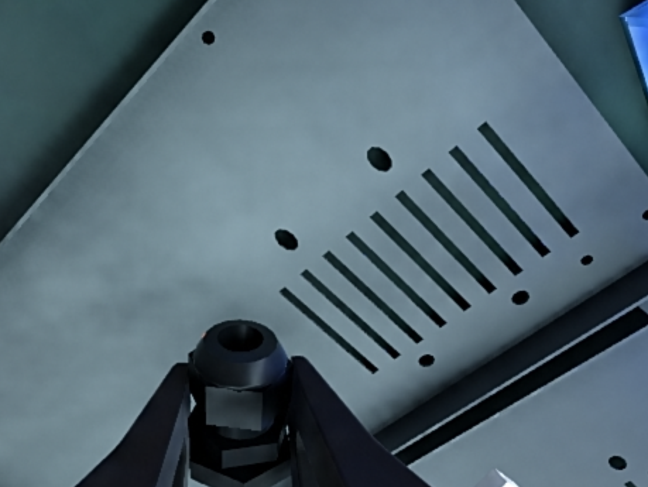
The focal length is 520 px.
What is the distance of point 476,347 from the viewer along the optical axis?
145 mm

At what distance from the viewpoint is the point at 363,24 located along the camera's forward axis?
0.10 meters

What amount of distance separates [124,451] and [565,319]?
110 mm

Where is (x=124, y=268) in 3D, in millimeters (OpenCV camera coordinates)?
(-49, 6, 119)

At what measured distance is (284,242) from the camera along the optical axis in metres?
0.13

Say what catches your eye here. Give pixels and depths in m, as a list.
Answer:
- black cable gland [222, 424]: 0.097 m

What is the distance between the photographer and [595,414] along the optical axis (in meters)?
0.16

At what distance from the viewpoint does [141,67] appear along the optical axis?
0.10 m

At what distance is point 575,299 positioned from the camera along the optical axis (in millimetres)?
143

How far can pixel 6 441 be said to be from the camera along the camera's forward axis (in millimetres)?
138

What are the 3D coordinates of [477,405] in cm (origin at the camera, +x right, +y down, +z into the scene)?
(3.6, 4.2, 15.0)

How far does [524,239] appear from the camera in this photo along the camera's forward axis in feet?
0.43
